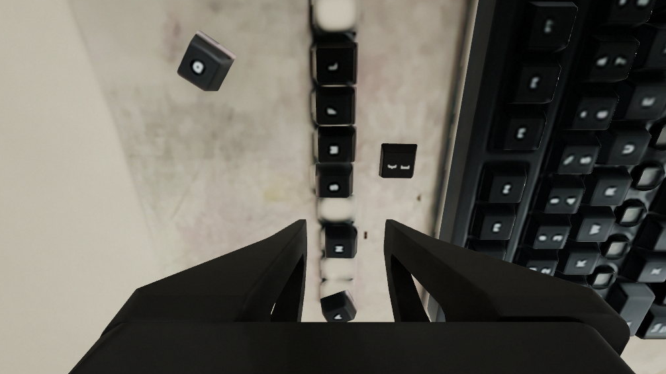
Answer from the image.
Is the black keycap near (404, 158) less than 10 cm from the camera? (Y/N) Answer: N
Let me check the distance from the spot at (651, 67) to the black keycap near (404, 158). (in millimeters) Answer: 95 mm
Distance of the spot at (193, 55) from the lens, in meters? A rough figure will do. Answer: 0.13 m
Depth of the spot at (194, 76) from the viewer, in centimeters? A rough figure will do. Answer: 13 cm
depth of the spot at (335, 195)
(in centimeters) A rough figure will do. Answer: 16 cm
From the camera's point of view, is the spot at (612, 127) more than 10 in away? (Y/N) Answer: N
